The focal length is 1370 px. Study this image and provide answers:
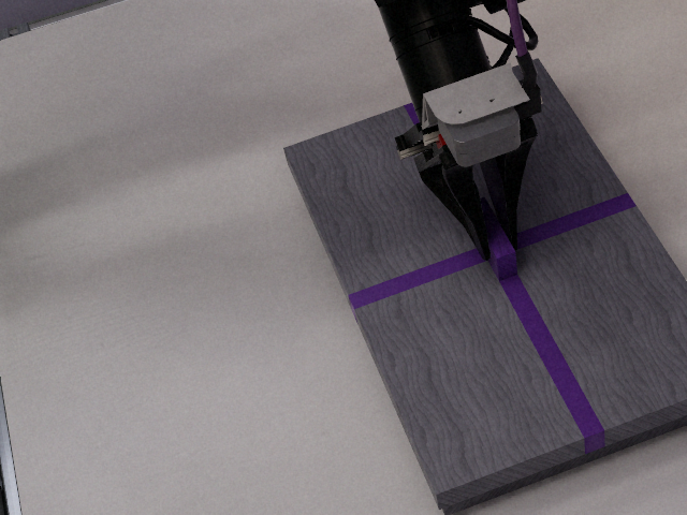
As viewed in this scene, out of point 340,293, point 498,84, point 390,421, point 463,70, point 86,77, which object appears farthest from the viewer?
point 86,77

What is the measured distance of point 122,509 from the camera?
936 mm

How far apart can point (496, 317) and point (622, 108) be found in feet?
0.846

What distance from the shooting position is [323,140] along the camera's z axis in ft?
3.509

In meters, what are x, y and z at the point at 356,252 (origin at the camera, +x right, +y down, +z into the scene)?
(0.010, -0.004, 0.992)

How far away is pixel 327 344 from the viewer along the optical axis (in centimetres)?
99.7

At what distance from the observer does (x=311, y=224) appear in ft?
3.520

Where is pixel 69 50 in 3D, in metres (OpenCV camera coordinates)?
(-0.251, -0.189, 1.251)

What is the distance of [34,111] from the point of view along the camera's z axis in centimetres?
120.7

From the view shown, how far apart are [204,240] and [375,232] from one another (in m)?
0.154

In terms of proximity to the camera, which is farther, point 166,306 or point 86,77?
point 86,77

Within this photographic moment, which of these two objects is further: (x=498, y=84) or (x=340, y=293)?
(x=340, y=293)

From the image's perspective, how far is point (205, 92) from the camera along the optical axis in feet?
3.897

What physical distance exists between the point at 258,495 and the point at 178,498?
0.055 m

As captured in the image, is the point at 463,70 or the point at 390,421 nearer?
the point at 463,70

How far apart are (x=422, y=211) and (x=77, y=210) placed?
29.9 centimetres

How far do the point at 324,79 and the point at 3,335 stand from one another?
34.7cm

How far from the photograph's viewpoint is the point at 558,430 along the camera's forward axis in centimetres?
87.3

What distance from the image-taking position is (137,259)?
1078 mm

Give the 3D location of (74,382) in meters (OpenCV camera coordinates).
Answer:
(-0.199, 0.092, 1.011)

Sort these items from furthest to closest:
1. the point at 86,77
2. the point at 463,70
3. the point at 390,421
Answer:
the point at 86,77 > the point at 390,421 > the point at 463,70

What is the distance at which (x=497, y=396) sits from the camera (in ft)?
2.942

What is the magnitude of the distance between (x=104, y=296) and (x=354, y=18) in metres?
0.350
